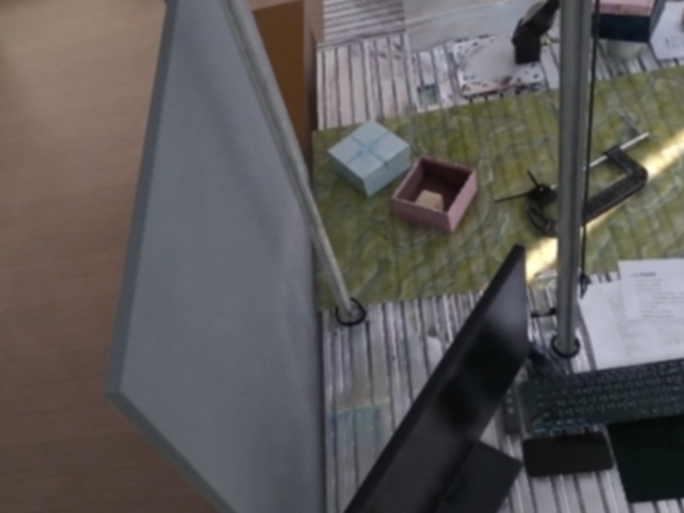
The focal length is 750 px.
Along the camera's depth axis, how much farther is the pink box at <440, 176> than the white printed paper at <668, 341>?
about 0.37m

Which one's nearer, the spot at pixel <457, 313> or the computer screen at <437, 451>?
the computer screen at <437, 451>

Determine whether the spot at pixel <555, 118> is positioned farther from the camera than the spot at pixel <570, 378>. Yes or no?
yes

